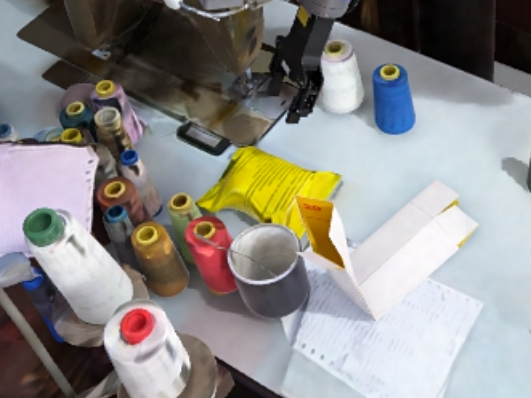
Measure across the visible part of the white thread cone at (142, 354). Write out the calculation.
True span ≈ 6.3 cm
Edges: (115, 368), (177, 337)
Span in the image = √((177 − 115)² + (368 − 337)²) = 69 px
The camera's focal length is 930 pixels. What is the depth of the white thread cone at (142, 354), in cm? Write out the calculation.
Depth = focal length × true span ÷ span in the image = 930 × 6.3 ÷ 69 = 84.9 cm
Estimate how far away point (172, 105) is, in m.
1.343
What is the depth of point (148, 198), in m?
1.178
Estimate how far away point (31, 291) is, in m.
1.011
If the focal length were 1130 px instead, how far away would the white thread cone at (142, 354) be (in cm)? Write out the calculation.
Depth = focal length × true span ÷ span in the image = 1130 × 6.3 ÷ 69 = 103.2 cm
